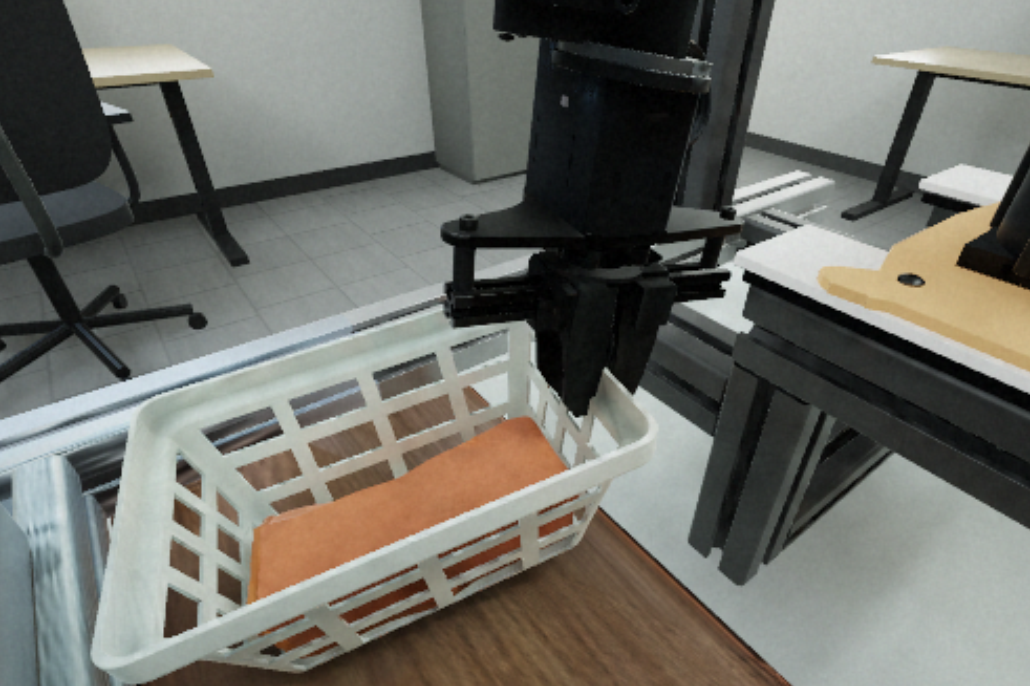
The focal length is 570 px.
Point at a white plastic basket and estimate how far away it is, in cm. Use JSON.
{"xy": [145, 468], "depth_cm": 17.7}
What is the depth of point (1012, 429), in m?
0.177
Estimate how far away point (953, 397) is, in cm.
18.8
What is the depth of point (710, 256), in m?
0.193
